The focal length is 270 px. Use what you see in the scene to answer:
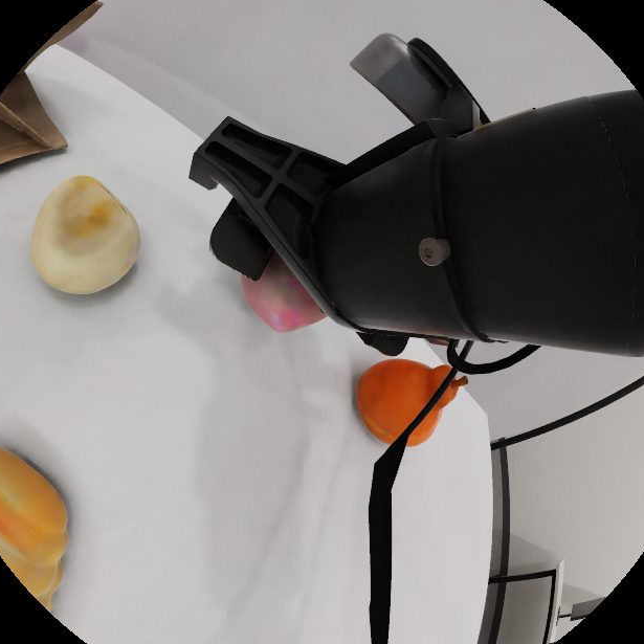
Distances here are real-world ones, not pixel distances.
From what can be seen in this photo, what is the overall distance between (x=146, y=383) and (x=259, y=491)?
0.284 feet

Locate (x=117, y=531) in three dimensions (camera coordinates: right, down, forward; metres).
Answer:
(-0.093, 0.095, 0.072)

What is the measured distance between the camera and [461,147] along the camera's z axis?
4.4 cm

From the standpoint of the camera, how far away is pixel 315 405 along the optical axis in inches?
7.50

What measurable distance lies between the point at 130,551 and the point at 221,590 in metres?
0.051

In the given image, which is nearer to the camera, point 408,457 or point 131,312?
point 131,312

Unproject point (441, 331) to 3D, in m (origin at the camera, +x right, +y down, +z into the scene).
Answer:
(0.030, 0.002, 0.063)

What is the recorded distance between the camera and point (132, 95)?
7.68 inches

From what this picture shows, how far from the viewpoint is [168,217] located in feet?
0.569

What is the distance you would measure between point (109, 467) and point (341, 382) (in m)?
0.178

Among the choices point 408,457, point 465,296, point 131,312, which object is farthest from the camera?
point 408,457

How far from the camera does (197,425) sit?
0.422 feet

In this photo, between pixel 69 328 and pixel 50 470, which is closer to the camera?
pixel 50 470

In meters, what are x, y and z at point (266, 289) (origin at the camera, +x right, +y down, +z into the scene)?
(-0.027, -0.016, 0.130)

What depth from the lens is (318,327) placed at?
0.764ft

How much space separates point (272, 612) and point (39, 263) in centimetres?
22.2

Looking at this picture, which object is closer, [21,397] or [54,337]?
[21,397]

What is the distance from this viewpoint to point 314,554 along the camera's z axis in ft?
0.421

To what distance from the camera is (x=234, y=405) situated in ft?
0.489

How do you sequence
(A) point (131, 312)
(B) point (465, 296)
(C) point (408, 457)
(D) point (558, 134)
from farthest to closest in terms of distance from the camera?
1. (C) point (408, 457)
2. (A) point (131, 312)
3. (B) point (465, 296)
4. (D) point (558, 134)

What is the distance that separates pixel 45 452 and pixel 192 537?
0.082 meters

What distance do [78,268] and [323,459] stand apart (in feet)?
0.602

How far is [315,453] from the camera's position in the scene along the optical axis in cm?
17.0
